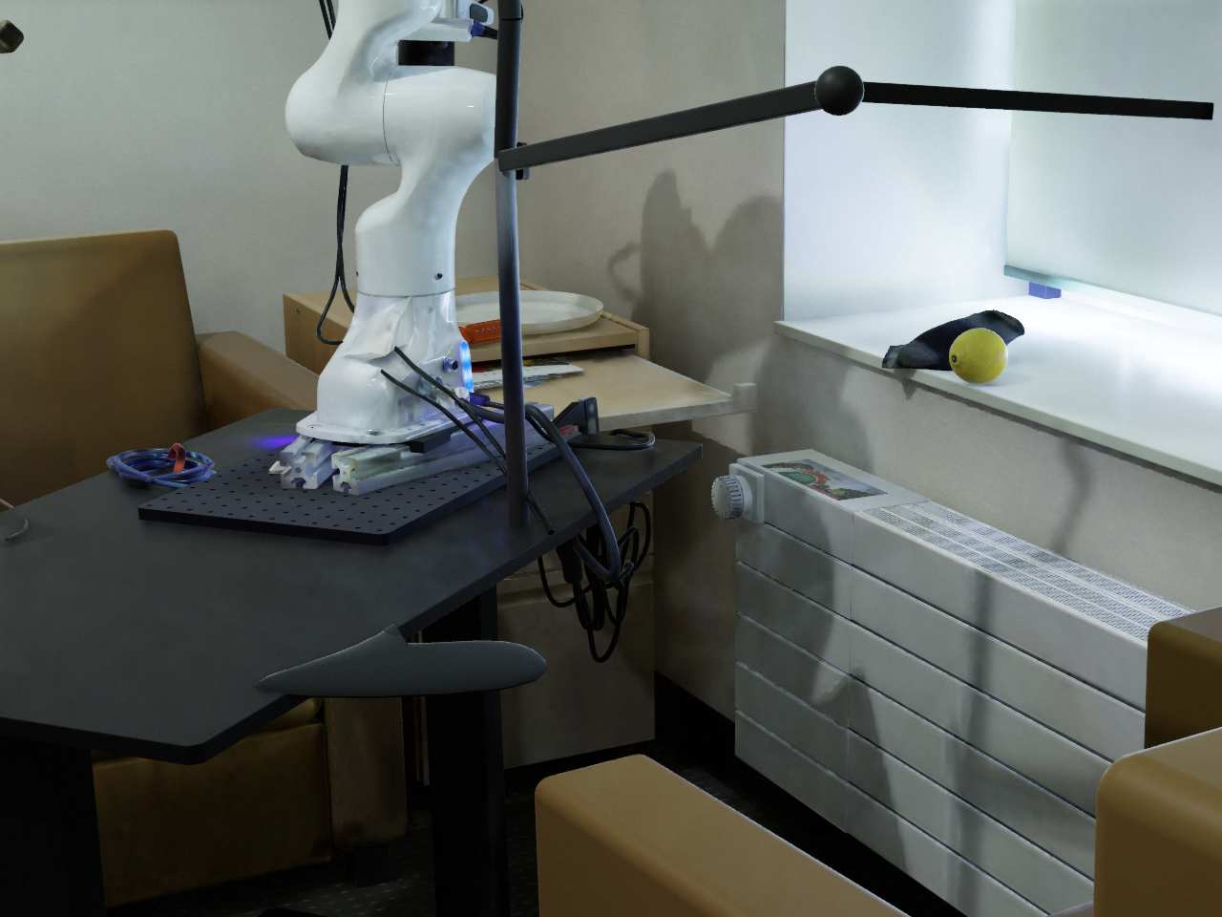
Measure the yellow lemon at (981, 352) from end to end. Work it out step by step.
Physical size: about 6.9 cm
Endpoints: (958, 376), (999, 336)
Apparent size = sqrt((999 - 958)^2 + (376 - 336)^2) = 57 px
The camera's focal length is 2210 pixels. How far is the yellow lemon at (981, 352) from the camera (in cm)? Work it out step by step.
Depth = focal length * physical size / apparent size = 2210 * 6.9 / 57 = 267.5 cm
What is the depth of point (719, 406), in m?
2.962
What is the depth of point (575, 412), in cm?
260.6
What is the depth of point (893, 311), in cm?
316.9
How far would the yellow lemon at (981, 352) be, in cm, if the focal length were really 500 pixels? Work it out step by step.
Depth = focal length * physical size / apparent size = 500 * 6.9 / 57 = 60.5 cm
